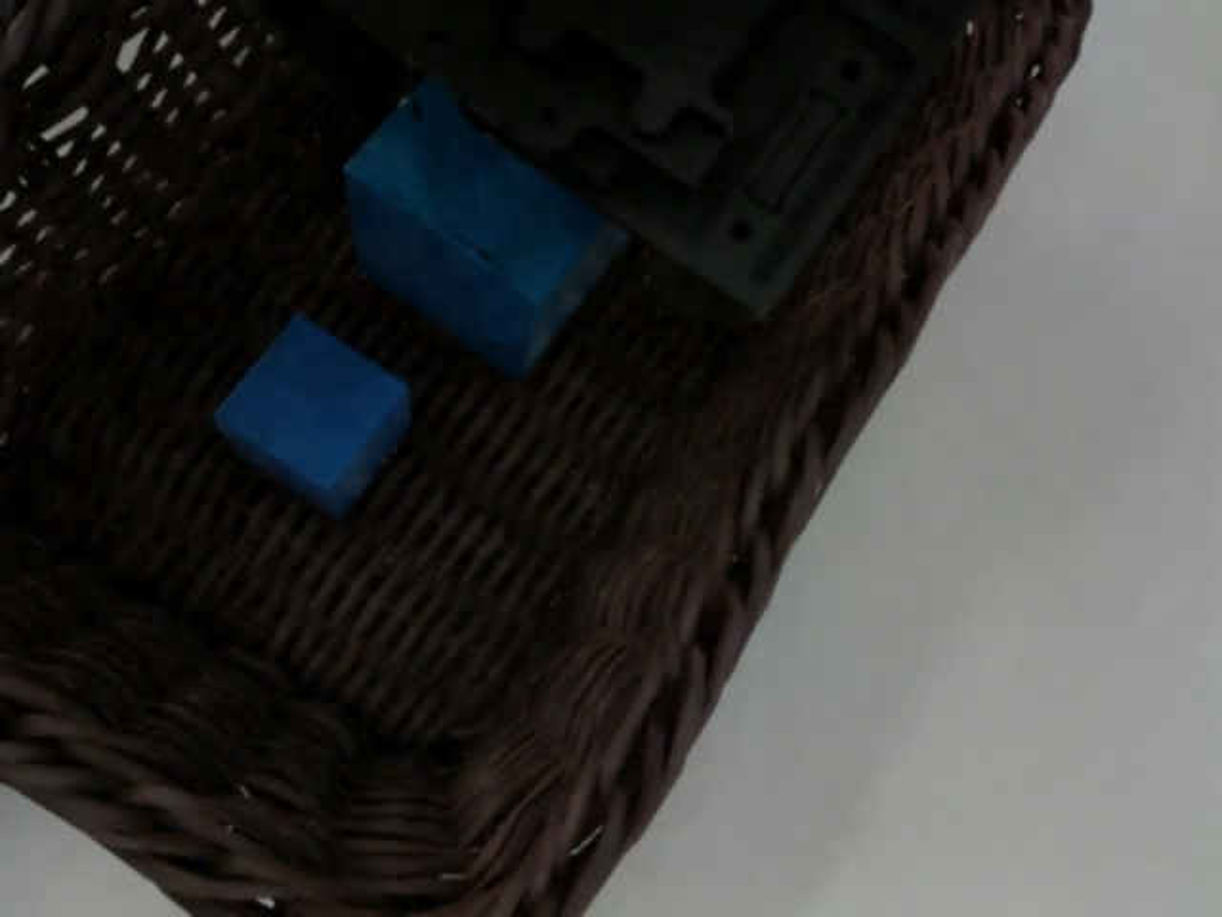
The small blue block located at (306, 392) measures 4 cm across.
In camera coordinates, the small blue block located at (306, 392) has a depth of 22 cm.
